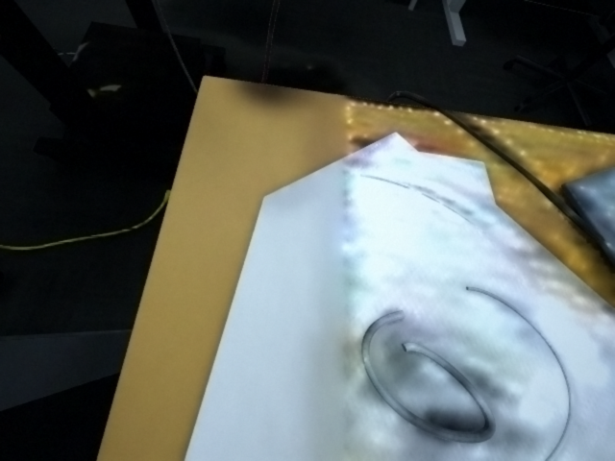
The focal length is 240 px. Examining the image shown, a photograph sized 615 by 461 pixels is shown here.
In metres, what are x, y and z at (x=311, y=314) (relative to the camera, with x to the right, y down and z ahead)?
(0.003, 0.062, 0.180)

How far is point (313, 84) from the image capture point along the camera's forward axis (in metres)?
1.313

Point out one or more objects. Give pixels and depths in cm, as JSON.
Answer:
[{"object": "yellow power cord", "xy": [167, 194], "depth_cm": 96.8}]

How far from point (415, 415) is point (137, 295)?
0.960m

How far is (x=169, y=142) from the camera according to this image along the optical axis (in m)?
0.955

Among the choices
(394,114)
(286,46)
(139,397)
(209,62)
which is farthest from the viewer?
(286,46)

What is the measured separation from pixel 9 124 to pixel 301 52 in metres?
1.381

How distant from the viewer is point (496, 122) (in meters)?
0.283

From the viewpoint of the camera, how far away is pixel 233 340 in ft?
0.549

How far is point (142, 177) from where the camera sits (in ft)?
3.283

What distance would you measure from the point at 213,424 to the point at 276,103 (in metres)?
0.273

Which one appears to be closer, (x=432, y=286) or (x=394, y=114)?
(x=432, y=286)

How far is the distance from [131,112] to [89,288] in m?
0.629

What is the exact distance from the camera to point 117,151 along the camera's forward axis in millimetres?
866

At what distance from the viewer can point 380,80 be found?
4.586ft

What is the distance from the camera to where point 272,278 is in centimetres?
18.5

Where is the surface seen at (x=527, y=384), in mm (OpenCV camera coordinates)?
(164, 115, 182)

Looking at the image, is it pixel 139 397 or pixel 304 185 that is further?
pixel 304 185
